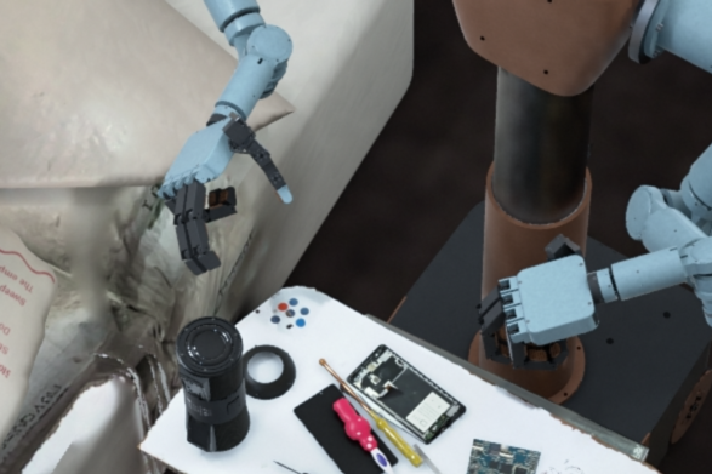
Operator: How wide does the black cylindrical speaker @ <215, 399> measure in feet?
Robot: 0.3
Operator: What's the distance from my viewpoint to the black cylindrical speaker @ <215, 399> in feet?
Robot: 14.2
Operator: what is distance between the pink handled toothbrush @ <359, 424> and the black cylindrical speaker @ <215, 399>
Answer in feet.
Robot: 0.8
Operator: What's the as-the-crow-flies distance from the blue-green circuit board @ <516, 460> to the black phone screen @ <332, 437> in feet?
Robot: 0.8
